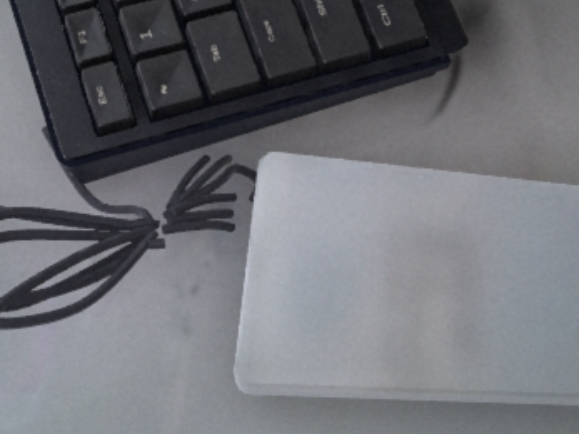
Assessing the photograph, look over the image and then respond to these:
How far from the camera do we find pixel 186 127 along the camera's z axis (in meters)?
0.277

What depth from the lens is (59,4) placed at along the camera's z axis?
0.938 feet

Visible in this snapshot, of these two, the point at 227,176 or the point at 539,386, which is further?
the point at 227,176

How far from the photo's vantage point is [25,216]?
9.68 inches

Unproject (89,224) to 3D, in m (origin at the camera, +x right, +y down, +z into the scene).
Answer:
(-0.056, 0.002, 0.252)

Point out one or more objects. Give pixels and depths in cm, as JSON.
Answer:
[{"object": "dark grey cable", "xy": [0, 212], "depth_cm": 24.2}, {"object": "white power bank", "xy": [346, 246], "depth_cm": 26.1}]

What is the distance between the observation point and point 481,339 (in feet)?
0.835

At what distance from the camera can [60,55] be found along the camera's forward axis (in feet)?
0.916

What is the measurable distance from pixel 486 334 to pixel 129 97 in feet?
0.420

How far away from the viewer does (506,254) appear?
10.30 inches

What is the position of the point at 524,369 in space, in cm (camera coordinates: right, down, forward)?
(6.6, 4.3, 25.3)

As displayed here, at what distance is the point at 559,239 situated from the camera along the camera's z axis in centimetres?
26.3

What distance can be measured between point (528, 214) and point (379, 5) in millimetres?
83

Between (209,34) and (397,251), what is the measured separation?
3.54 inches

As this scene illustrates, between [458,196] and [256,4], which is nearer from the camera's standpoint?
[458,196]

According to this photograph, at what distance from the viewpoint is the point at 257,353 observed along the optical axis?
0.252 meters

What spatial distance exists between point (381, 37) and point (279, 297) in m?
0.092
